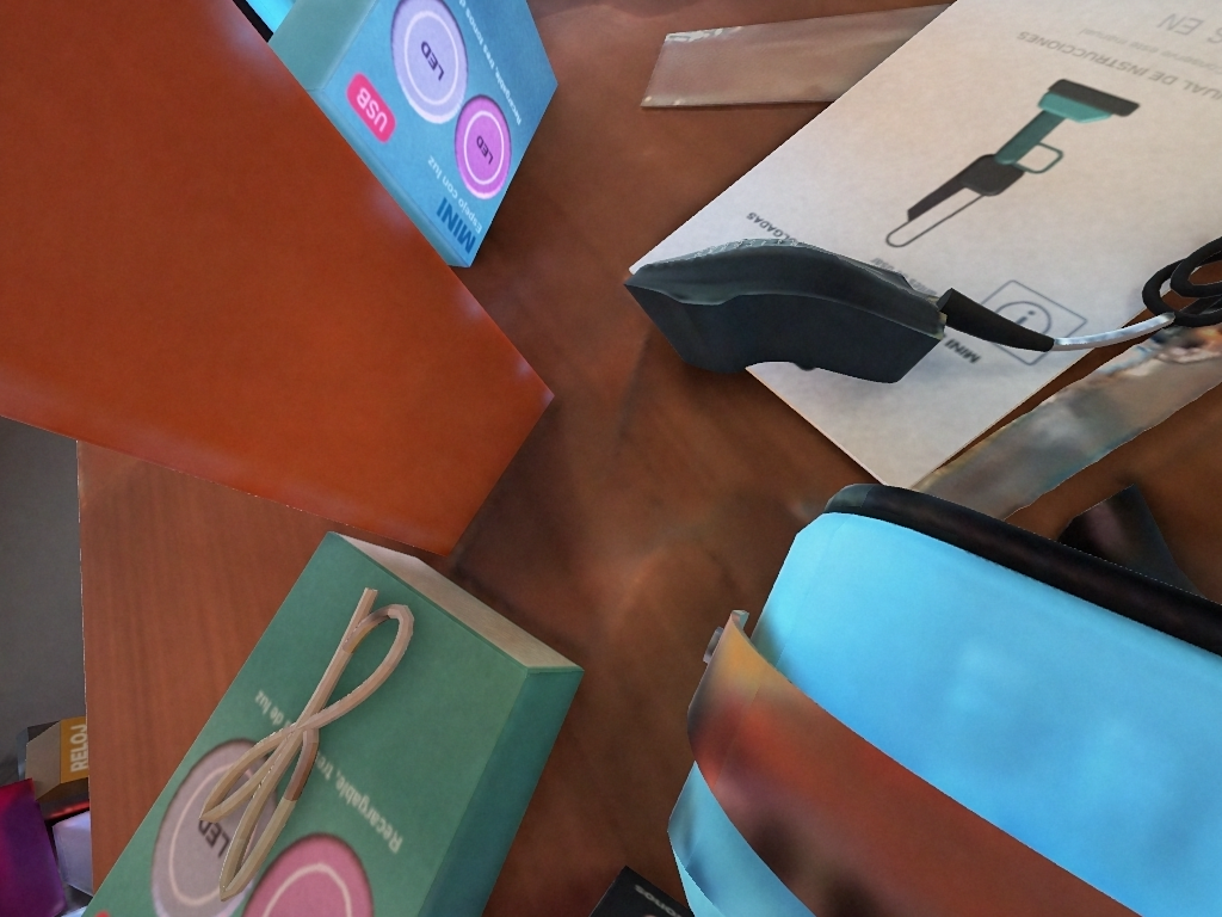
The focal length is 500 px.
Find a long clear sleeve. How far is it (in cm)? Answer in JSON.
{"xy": [748, 57], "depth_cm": 23.7}
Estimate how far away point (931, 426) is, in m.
0.153
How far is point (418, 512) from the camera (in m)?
0.166
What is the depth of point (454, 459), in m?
0.169
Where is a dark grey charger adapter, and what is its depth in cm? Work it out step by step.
Location: (788, 299)
Opposite edges: (633, 297), (946, 317)
Apparent size = sqrt((946 - 633)**2 + (317 - 297)**2) = 314 px
Real size ~ 8.7 cm
Distance from the camera = focal length * real size / apparent size = 500 * 8.7 / 314 = 13.9 cm
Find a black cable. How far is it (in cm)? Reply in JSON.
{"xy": [967, 318], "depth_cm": 14.0}
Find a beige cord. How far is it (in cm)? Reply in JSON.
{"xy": [275, 771], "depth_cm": 12.5}
